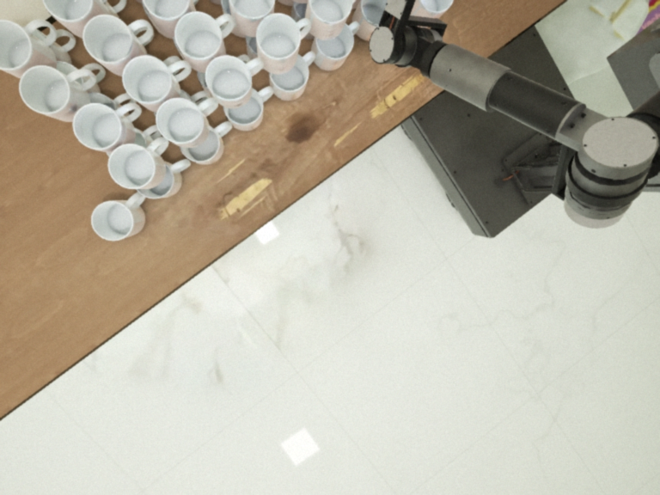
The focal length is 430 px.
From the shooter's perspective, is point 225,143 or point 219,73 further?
point 225,143

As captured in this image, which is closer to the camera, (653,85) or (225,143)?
(653,85)

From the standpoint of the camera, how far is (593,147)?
55.6 centimetres

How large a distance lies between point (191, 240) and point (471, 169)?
0.936 meters

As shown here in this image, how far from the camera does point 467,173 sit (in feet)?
4.757

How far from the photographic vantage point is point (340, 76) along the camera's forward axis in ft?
3.383

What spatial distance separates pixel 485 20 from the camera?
1.066 m

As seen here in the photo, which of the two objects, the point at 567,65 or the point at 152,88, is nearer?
the point at 152,88

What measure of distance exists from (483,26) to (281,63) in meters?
0.554

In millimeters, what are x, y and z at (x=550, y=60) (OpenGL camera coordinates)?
(732, 621, -1445)

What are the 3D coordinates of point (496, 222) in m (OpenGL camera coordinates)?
(0.569, 0.087, -1.489)

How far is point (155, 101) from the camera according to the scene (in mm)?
797

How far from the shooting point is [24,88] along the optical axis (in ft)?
2.534

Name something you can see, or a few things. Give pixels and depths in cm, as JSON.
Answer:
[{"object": "mug", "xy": [203, 33], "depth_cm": 87.7}]

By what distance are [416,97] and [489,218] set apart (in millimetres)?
598

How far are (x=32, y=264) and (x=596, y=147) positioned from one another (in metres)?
1.110

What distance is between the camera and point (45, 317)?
1000 millimetres

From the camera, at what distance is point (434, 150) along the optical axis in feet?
4.709
